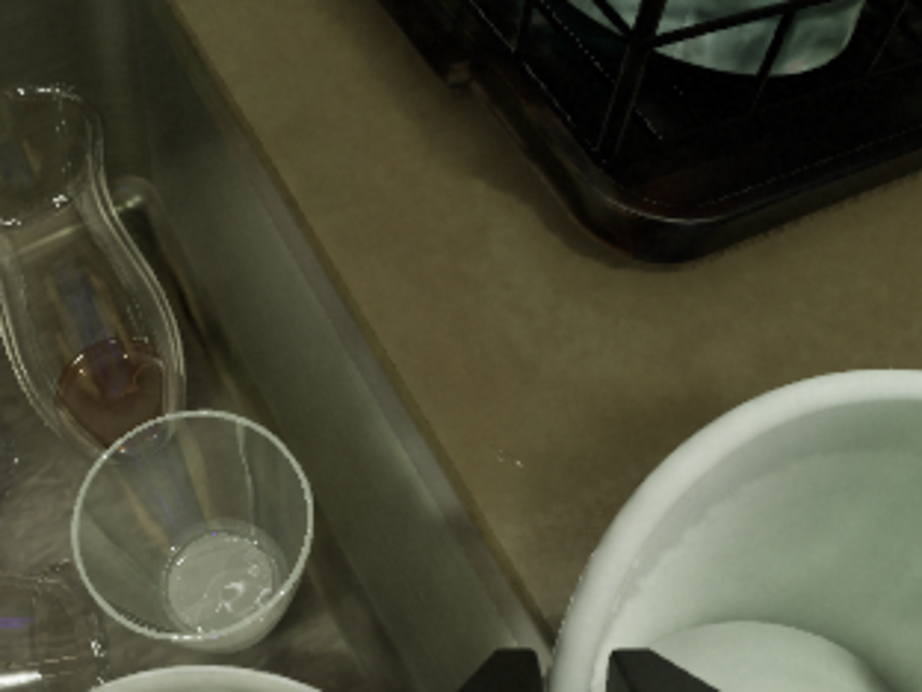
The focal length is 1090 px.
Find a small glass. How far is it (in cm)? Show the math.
Location: (190, 486)
Edge pixels: (141, 632), (247, 420)
Size in the image = sqrt((247 - 141)^2 + (632 - 420)^2) = 237 px
Actual size ≈ 7.6 cm
Distance = focal length * actual size / size in the image = 1090 * 7.6 / 237 = 35.0 cm
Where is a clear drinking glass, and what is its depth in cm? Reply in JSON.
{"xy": [13, 178], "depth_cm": 30.9}
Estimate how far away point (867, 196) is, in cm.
26.4
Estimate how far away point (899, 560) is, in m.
0.145
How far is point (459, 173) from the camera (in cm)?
25.2
